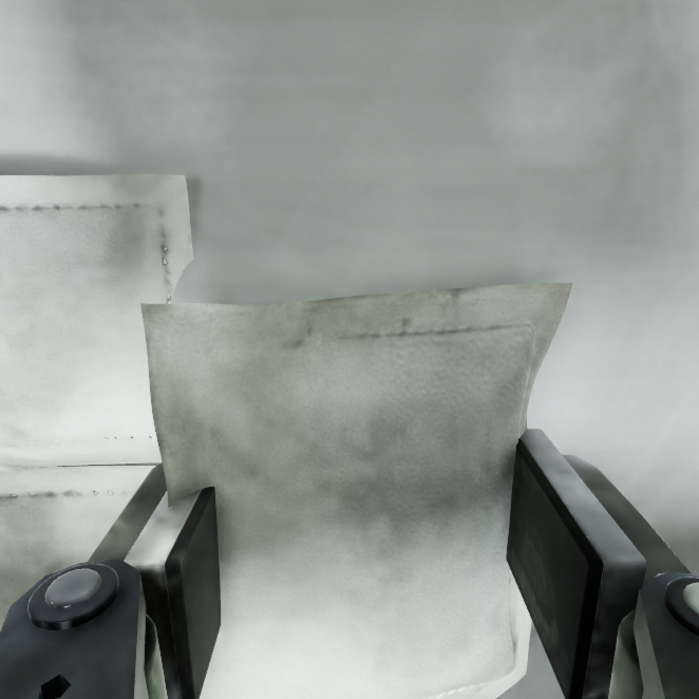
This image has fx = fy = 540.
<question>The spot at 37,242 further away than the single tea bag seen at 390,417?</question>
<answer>yes</answer>
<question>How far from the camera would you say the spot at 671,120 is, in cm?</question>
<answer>approximately 10.9 cm</answer>
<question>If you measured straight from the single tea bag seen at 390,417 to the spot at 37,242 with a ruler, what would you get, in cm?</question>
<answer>approximately 8.5 cm</answer>
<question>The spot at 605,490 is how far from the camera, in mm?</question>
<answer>approximately 80 mm</answer>
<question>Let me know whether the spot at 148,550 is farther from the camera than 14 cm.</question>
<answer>no</answer>
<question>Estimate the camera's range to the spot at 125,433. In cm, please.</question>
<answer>approximately 12.4 cm</answer>
